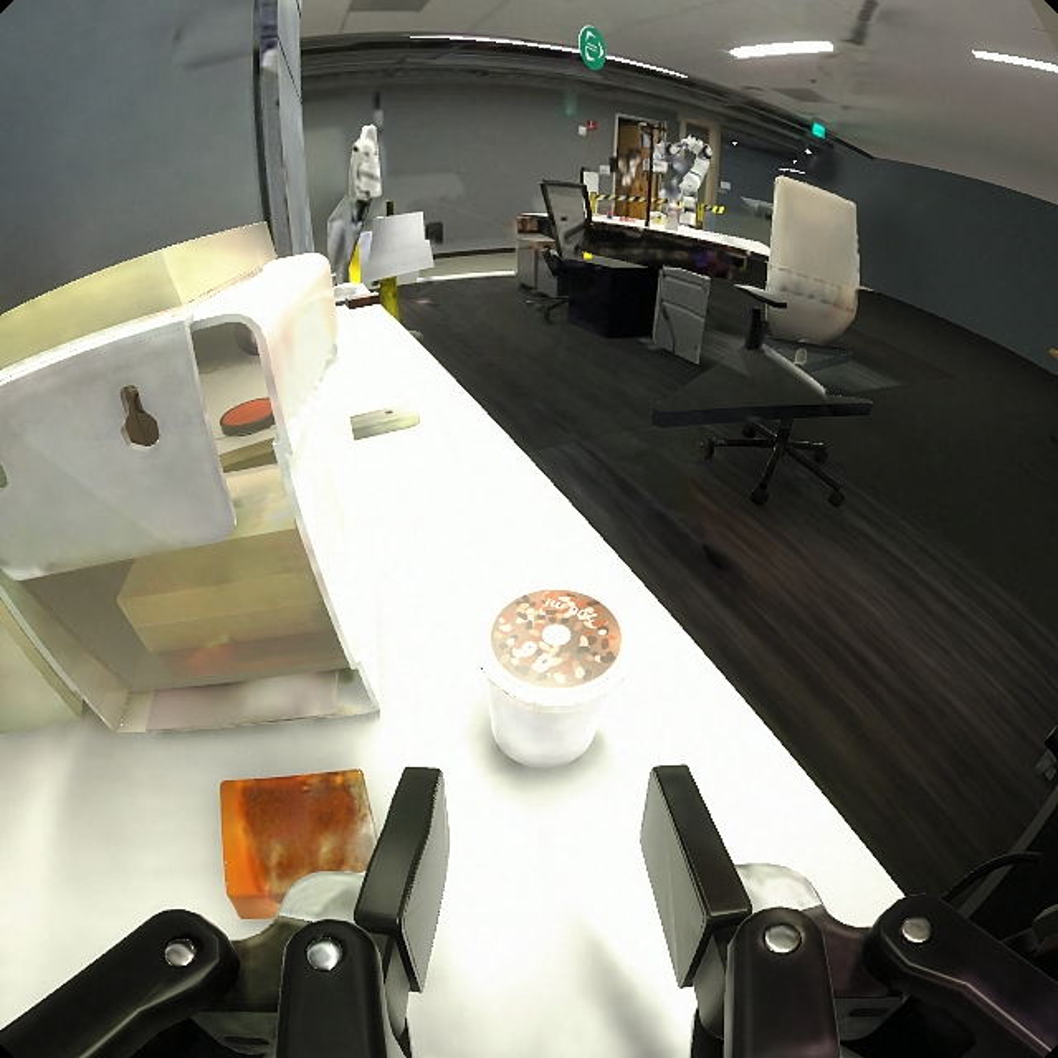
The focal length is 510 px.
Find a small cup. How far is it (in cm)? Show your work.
Location: (548, 635)
Opposite edges: (474, 629), (608, 702)
Size in the image = √((608 - 474)² + (702 - 629)²) = 153 px
Physical size ≈ 4.3 cm
Depth = focal length × physical size / size in the image = 510 × 4.3 / 153 = 14.3 cm
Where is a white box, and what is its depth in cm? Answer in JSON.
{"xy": [240, 638], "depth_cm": 15.1}
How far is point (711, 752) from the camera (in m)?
0.15
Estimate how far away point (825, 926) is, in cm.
4.6
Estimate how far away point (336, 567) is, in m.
0.15
